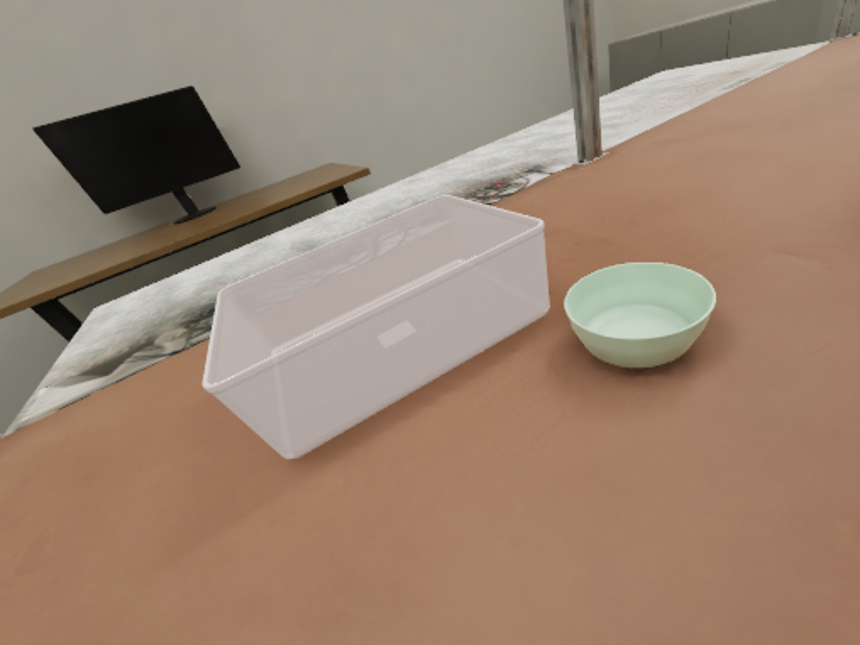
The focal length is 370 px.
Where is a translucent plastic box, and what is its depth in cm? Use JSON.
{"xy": [278, 358], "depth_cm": 28.2}
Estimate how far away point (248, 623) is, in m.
0.236
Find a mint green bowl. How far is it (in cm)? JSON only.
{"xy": [656, 298], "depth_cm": 36.8}
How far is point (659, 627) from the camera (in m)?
0.184
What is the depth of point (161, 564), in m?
0.288
